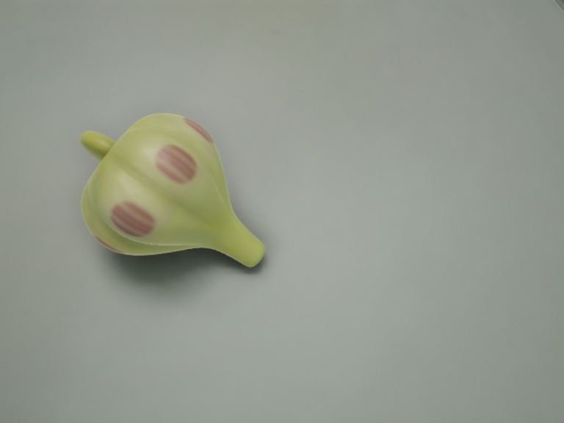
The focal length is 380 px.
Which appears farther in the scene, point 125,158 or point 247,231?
point 247,231

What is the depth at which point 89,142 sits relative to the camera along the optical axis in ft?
0.45

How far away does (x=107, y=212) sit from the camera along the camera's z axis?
0.424 feet

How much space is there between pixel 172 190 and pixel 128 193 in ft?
0.05

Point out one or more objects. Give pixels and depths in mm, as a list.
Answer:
- yellow-green garlic bulb [179, 199]: 134 mm

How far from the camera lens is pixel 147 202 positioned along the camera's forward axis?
0.13m

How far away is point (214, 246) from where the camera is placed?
0.533 ft

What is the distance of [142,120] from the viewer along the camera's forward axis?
141 mm

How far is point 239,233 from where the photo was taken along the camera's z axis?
16.5 centimetres

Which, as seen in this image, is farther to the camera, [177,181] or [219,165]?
[219,165]

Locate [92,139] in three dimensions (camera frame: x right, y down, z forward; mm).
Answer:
(-69, -26, 138)

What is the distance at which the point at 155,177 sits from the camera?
128 millimetres

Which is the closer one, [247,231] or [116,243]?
[116,243]

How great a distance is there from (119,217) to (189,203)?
0.02m

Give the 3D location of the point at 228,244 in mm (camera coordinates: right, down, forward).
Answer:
(-23, 14, 163)

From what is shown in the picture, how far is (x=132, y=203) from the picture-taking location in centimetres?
12.7

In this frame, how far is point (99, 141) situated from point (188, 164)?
3.5cm
